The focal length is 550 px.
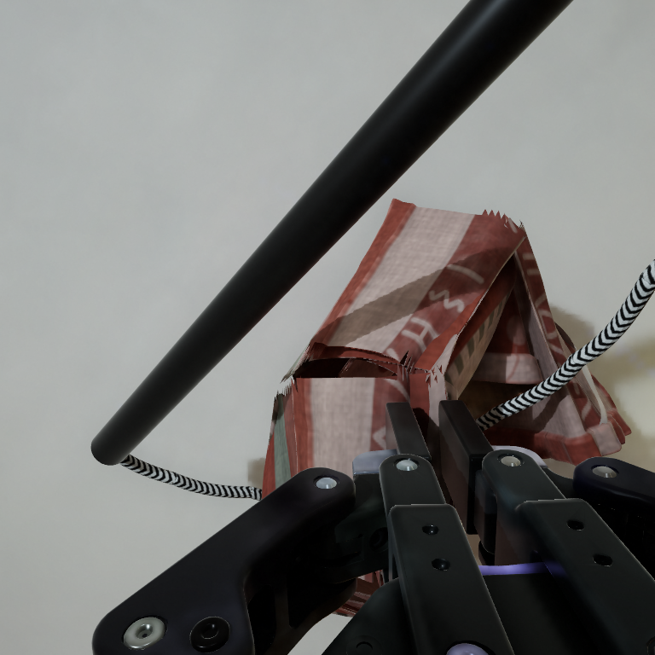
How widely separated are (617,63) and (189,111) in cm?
22.4

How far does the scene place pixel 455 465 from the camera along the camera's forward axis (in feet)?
0.48

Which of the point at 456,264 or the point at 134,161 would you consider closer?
the point at 456,264

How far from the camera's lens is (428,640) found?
7.1 cm

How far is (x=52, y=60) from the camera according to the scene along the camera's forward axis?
0.25 m

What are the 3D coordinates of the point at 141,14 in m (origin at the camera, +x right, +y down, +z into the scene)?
(-0.085, -0.143, 0.253)

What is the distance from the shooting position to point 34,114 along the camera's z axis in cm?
25.6

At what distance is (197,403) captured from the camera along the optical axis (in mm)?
304

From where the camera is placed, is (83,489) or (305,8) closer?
(305,8)

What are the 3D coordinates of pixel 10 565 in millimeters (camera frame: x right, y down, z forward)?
(-178, 134, 311)

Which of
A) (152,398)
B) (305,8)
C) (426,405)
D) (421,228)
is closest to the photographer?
(426,405)

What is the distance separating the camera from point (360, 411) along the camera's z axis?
0.18 meters

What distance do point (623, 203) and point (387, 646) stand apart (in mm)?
306

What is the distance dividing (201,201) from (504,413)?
17.5 centimetres

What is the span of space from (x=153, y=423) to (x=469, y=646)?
0.16 metres

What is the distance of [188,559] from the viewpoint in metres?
0.09

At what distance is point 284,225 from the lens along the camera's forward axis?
0.15m
